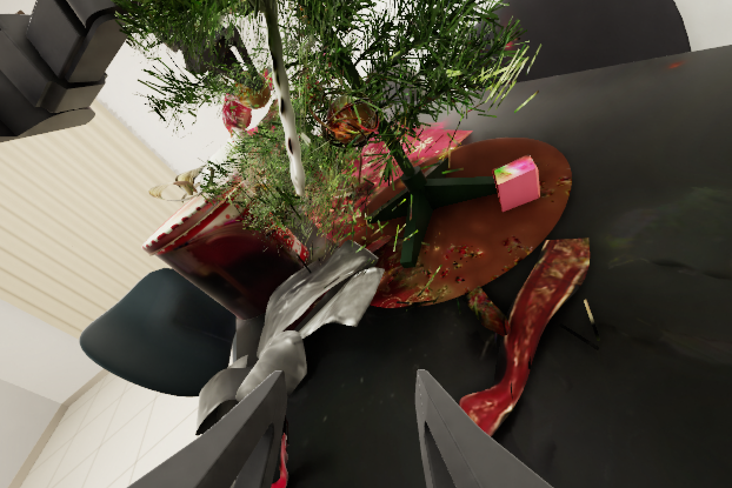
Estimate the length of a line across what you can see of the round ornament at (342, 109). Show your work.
Real span ≈ 3.9 cm
Opposite edges: (331, 87), (362, 146)
Span in pixels = √((362 - 331)² + (146 - 87)²) = 67 px
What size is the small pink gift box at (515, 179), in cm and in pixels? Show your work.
Real span ≈ 4.3 cm
Opposite edges: (509, 162), (525, 203)
Span in pixels = √((525 - 509)² + (203 - 162)²) = 44 px
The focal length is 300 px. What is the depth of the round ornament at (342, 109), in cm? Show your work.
Depth = focal length × real span / span in pixels = 300 × 3.9 / 67 = 17.5 cm
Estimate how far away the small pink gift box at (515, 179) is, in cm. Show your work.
Depth = focal length × real span / span in pixels = 300 × 4.3 / 44 = 29.3 cm
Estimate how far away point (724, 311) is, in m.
0.16
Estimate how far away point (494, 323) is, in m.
0.20
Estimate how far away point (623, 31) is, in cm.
37.9
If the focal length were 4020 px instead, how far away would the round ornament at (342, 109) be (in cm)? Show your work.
Depth = focal length × real span / span in pixels = 4020 × 3.9 / 67 = 234.0 cm
